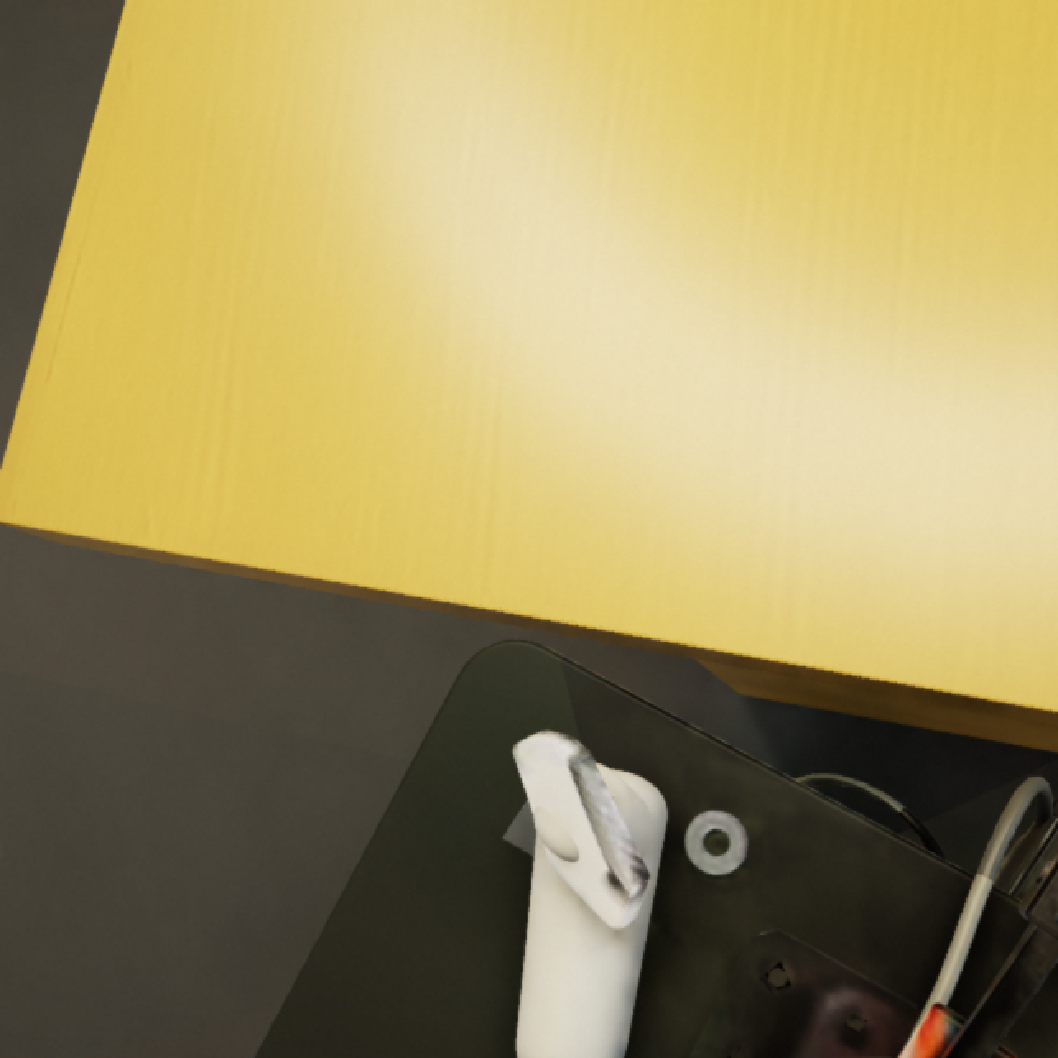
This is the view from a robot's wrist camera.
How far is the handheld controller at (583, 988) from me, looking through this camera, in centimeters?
36.1 cm
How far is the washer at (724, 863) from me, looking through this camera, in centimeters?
38.6 cm
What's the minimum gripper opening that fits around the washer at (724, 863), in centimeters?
2.0 cm
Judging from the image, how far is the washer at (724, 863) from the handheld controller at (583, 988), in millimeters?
58 mm
